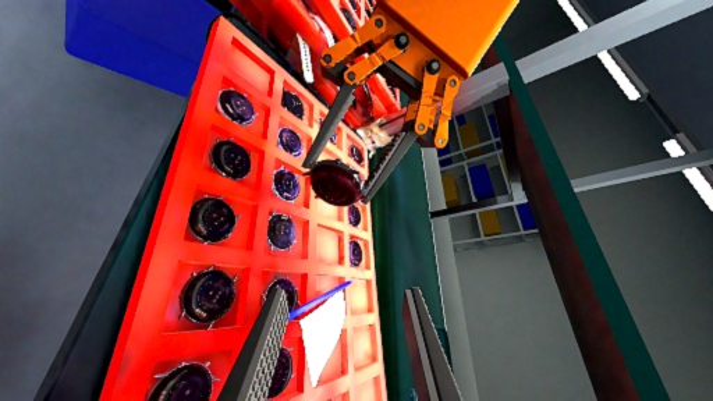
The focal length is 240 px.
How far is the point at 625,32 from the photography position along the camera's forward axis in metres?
0.336

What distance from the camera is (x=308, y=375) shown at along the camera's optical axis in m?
0.260

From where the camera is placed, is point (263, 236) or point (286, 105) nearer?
point (263, 236)

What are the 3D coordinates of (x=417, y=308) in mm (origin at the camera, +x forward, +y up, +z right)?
(116, -52, 29)

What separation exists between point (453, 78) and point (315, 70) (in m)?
0.328

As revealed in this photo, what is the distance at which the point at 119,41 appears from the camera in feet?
2.445

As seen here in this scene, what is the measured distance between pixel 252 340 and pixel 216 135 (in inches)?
8.93

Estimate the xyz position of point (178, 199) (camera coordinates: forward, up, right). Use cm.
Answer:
(20.2, 0.1, -14.8)

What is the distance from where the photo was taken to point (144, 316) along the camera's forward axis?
166 mm

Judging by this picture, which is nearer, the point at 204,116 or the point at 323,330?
the point at 204,116

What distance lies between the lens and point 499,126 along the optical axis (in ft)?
1.625

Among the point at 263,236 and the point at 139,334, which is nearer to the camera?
the point at 139,334

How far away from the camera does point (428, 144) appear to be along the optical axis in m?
0.193

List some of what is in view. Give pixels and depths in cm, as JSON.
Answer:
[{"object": "blue stick", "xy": [329, 294], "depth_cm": 31.3}, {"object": "white tissue", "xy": [325, 316], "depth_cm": 29.3}]

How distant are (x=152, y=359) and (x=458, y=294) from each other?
1.037 metres

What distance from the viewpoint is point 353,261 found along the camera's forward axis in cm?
38.8

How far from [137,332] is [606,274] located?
1.335 feet

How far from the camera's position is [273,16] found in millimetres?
349
